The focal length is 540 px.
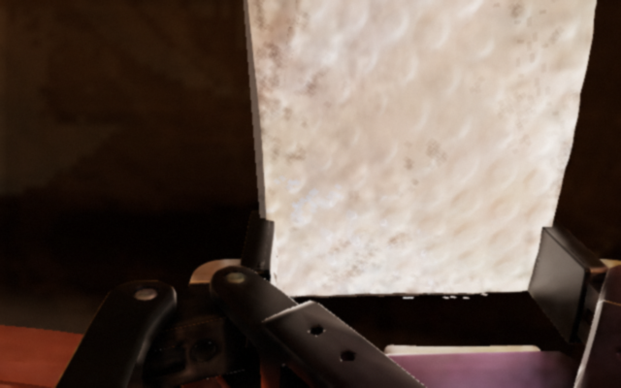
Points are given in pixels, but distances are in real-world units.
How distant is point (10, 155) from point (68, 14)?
0.305 ft

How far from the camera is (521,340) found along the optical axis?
29.1cm

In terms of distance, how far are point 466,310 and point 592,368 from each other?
0.20m

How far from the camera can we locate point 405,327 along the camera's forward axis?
0.30 m

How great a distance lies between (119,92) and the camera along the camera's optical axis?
21.9 cm

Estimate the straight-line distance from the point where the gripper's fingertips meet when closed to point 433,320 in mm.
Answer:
136

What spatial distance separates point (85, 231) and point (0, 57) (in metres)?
0.10

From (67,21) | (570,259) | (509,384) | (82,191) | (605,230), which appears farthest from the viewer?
(82,191)

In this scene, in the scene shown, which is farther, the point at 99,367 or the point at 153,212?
the point at 153,212

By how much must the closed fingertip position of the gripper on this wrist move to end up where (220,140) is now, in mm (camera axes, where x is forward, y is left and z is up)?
(53, 65, 33)

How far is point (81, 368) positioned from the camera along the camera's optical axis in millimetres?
91

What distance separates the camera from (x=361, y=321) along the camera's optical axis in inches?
11.95

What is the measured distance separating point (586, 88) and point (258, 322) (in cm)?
14.4

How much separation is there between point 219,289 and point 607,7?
14.3 cm

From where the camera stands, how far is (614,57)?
0.17 metres

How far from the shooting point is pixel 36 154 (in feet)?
0.83

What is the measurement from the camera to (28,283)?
0.34 m

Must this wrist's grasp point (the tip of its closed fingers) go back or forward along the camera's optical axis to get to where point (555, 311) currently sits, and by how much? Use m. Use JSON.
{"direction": "back", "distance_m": 0.031}

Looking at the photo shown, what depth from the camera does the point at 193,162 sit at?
0.784 ft

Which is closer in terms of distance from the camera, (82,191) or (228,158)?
(228,158)

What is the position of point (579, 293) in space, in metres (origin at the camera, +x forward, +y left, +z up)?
(0.131, -0.065, -0.024)

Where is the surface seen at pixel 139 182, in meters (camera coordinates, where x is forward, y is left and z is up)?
(0.254, 0.081, 0.005)

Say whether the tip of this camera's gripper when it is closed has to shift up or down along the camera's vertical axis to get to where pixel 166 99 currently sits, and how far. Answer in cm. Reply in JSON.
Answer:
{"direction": "up", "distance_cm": 4.9}

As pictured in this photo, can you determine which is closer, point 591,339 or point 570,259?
point 591,339

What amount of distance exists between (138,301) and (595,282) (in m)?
0.10

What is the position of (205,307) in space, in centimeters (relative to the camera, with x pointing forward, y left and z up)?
(11.8, 2.3, -2.5)

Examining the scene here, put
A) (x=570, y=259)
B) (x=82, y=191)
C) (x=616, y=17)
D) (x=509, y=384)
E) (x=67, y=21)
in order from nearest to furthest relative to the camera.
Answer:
(x=509, y=384)
(x=570, y=259)
(x=616, y=17)
(x=67, y=21)
(x=82, y=191)
